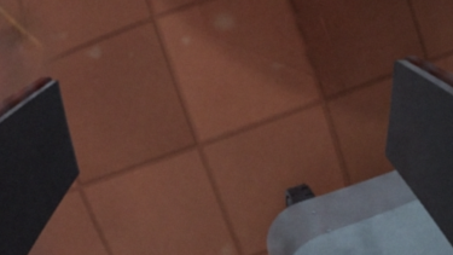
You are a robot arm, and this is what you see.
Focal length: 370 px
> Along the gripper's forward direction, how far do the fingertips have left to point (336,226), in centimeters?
Roughly 30.2 cm
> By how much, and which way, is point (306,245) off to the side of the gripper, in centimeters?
10.0 cm to the right
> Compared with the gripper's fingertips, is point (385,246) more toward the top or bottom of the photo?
Bottom
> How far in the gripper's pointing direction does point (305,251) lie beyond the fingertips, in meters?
Roughly 0.282 m
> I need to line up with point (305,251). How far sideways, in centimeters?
9.9 cm to the right
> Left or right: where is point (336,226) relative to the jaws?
Right
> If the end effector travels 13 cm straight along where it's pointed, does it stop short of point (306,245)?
Yes
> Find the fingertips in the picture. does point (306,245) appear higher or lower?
Lower
